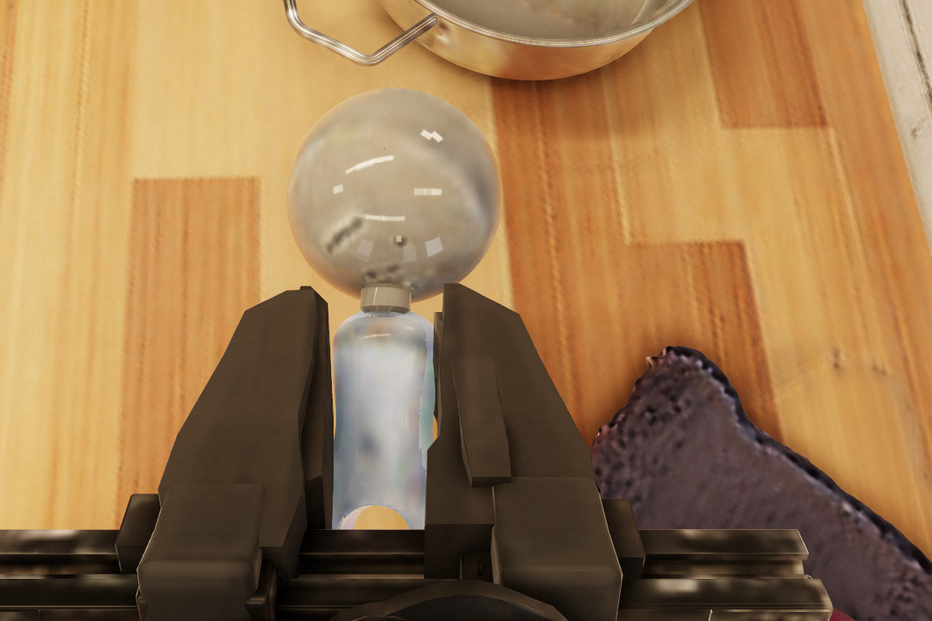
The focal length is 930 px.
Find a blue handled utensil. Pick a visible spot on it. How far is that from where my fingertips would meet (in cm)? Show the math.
Where the fingertips would meet: at (384, 359), depth ≈ 14.2 cm
Blue handled utensil: at (416, 177), depth ≈ 13.9 cm
Ahead = object depth - fingertip depth = 13.9 - 14.2 = -0.3 cm
Right of the fingertips ≈ 0.5 cm
Down from the fingertips ≈ -2.8 cm
Distance = sqrt(ahead^2 + right^2 + down^2) = sqrt((-0.3)^2 + 0.5^2 + (-2.8)^2) = 2.9 cm
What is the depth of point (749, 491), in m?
0.197
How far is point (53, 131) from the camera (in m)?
0.225
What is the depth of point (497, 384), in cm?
11.8
